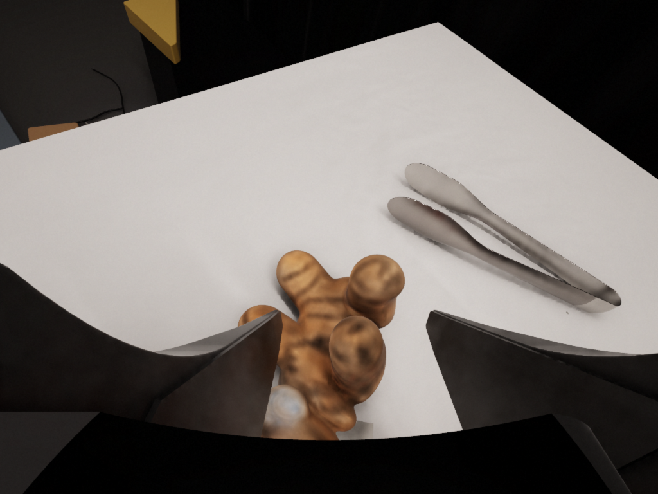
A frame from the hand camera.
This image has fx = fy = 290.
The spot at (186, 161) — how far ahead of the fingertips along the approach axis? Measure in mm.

~167 millimetres

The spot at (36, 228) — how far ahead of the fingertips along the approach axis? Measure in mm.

~85 millimetres

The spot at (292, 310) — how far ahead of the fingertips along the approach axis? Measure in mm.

~57 millimetres

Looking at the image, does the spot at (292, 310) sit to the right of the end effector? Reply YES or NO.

NO

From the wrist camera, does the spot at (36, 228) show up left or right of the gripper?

Left

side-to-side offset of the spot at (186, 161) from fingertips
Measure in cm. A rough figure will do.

Left 14 centimetres

